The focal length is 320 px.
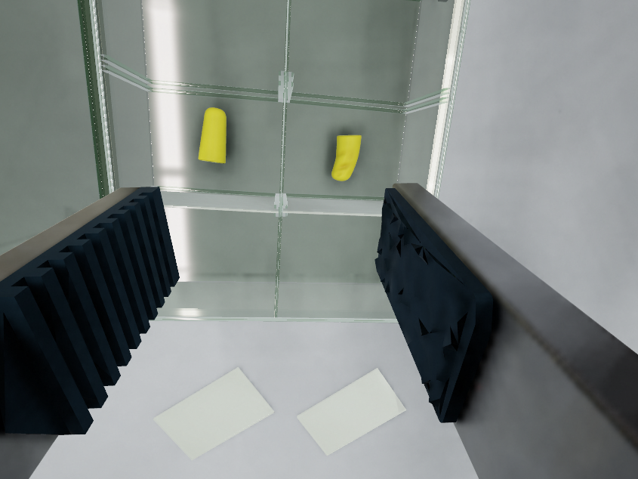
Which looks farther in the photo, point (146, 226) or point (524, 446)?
point (146, 226)

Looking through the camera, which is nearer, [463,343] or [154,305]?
[463,343]

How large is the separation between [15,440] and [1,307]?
17 mm

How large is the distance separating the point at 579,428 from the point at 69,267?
5.7cm

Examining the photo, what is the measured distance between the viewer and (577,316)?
0.03 meters

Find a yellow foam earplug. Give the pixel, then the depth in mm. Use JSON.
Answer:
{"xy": [216, 146], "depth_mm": 144}

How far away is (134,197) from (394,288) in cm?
5.6

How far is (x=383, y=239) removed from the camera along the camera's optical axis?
7.3cm

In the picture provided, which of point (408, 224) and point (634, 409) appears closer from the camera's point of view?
point (634, 409)

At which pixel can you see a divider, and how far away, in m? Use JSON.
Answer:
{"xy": [355, 205], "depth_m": 0.150}

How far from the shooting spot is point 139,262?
6.0 centimetres

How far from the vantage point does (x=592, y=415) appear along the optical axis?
0.079 ft

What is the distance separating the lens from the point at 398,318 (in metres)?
0.06

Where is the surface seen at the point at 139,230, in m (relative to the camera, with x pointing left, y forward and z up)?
(0.035, 0.060, 0.002)

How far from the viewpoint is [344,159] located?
0.15m

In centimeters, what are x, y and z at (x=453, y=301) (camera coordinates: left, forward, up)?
(-1.7, 4.0, -0.8)

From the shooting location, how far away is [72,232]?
0.05 m

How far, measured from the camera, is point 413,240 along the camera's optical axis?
0.178 ft
